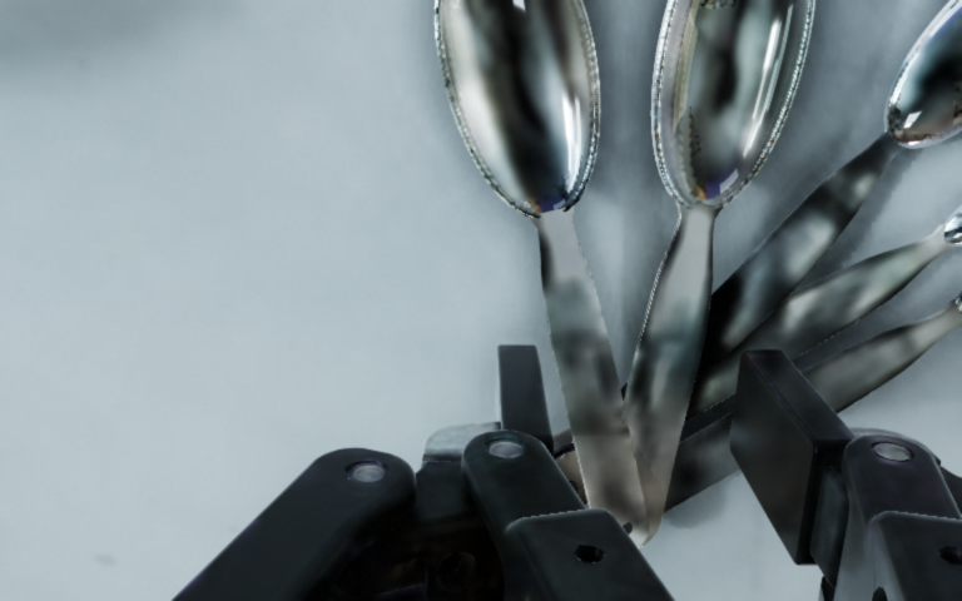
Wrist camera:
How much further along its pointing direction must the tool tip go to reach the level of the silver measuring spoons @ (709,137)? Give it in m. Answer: 0.010 meters
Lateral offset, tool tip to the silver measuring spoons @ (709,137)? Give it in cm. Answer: Right: 1.3 centimeters
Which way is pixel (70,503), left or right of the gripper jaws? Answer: Left
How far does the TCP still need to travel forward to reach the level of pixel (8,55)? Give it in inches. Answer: 0.5 inches
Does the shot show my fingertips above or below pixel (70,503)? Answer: Above
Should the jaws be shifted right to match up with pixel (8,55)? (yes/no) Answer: No
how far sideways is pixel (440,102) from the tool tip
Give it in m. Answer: Left: 0.035 meters
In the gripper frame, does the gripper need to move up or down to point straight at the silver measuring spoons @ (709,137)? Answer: Up
